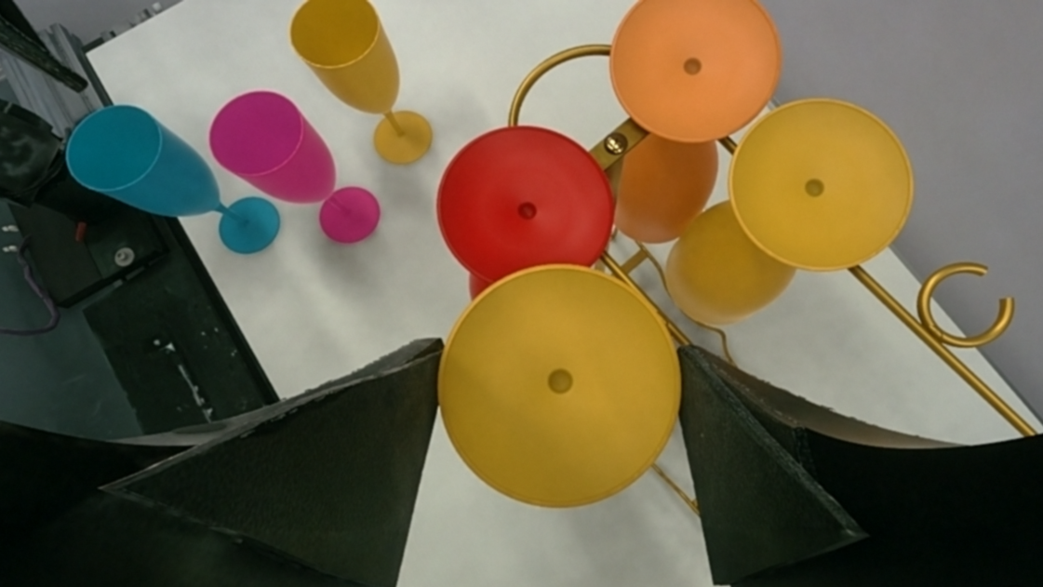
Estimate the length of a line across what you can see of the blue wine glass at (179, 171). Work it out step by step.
Actual size ≈ 7.2 cm
Endpoints: (161, 214), (191, 146)
Size in pixels = sqrt((191 - 161)^2 + (214 - 146)^2) = 74 px
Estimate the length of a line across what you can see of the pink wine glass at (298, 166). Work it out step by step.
Actual size ≈ 7.3 cm
Endpoints: (277, 198), (320, 135)
Size in pixels = sqrt((320 - 277)^2 + (198 - 135)^2) = 76 px
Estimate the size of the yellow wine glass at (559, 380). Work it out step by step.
Actual size ≈ 7.5 cm
Endpoints: (559, 264), (559, 507)
Size in pixels = 507 - 264 = 243 px
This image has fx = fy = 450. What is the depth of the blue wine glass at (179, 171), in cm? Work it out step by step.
Depth = focal length * actual size / size in pixels = 450 * 7.2 / 74 = 43.8 cm
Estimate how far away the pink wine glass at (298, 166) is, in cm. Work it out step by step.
Depth = focal length * actual size / size in pixels = 450 * 7.3 / 76 = 43.2 cm
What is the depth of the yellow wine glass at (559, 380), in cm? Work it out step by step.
Depth = focal length * actual size / size in pixels = 450 * 7.5 / 243 = 13.9 cm
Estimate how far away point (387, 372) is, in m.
0.103
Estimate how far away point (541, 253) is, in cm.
19.0
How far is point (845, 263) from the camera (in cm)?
18.4
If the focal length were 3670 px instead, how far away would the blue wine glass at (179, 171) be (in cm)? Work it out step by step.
Depth = focal length * actual size / size in pixels = 3670 * 7.2 / 74 = 357.1 cm
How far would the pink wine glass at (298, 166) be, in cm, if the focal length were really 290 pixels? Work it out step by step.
Depth = focal length * actual size / size in pixels = 290 * 7.3 / 76 = 27.9 cm
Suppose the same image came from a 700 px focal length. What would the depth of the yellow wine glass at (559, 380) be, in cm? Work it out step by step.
Depth = focal length * actual size / size in pixels = 700 * 7.5 / 243 = 21.6 cm
